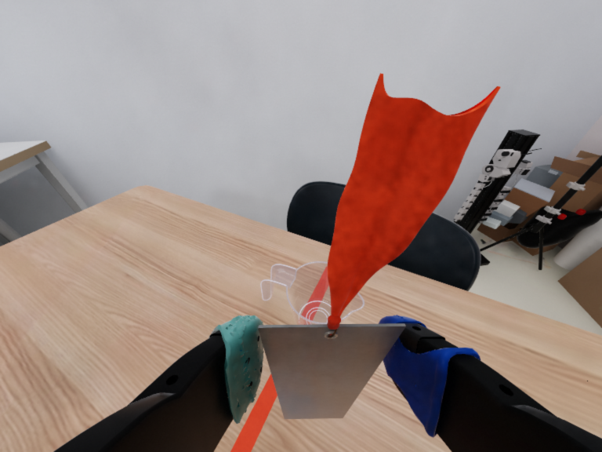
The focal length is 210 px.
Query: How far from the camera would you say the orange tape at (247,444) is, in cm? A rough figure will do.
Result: It's about 23 centimeters away.
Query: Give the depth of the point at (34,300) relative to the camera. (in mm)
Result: It's roughly 356 millimeters from the lens.
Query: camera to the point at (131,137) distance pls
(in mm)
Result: Maybe 900 millimeters.
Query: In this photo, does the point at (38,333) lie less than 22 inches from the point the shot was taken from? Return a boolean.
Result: True
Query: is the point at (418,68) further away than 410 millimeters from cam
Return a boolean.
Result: True
